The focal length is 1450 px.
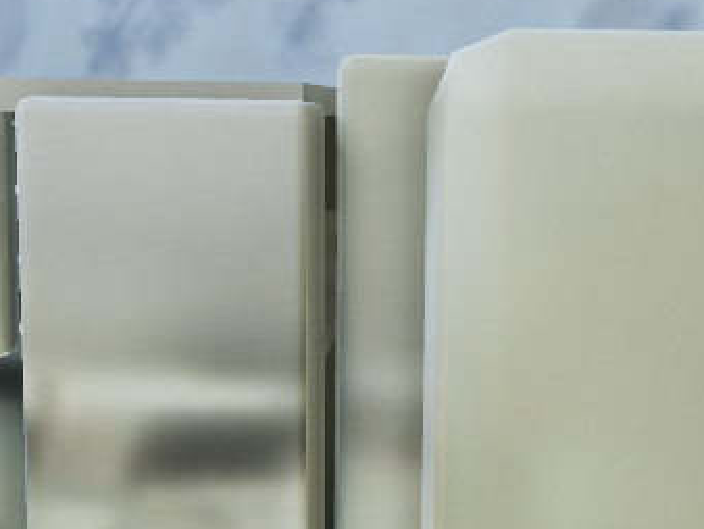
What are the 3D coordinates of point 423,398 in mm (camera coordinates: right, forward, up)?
(4, 89, -8)

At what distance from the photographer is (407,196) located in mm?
89

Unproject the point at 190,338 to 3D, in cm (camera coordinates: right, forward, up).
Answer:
(-1.0, 8.8, -0.4)

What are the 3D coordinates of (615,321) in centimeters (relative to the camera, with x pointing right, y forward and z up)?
(1.5, 8.2, -0.3)

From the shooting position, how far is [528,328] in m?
0.08

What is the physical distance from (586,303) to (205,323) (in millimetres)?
23

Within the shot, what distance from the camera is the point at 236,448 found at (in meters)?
0.09

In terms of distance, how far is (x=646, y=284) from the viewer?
0.269ft

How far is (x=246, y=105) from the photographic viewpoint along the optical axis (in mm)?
87

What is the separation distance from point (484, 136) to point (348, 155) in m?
0.01

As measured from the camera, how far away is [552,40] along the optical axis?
0.276 feet

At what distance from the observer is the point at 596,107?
8.1 centimetres

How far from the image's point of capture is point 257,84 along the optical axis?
0.293 ft

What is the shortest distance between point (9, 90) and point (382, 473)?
0.03 metres

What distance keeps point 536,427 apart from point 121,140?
3.0 cm

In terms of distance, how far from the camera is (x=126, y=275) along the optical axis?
88 millimetres
